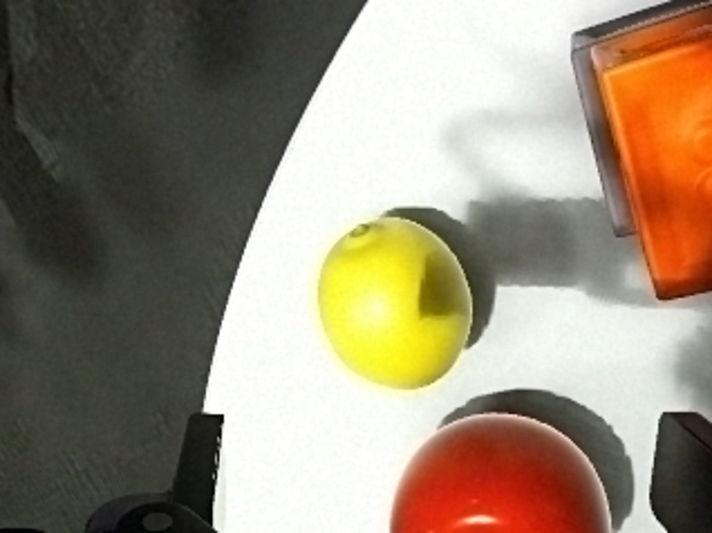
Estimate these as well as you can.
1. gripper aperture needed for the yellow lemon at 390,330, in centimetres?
5.2
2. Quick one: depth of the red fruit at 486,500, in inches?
10.5
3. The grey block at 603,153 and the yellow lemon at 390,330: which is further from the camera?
yellow lemon
